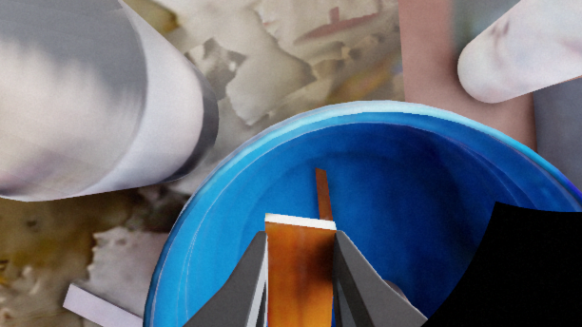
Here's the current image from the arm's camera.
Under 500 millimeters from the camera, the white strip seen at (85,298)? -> yes
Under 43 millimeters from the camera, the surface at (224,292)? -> no
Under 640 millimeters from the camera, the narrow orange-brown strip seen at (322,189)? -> yes
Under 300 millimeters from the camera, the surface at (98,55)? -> yes
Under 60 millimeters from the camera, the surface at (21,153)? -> no
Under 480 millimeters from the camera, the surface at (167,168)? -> yes
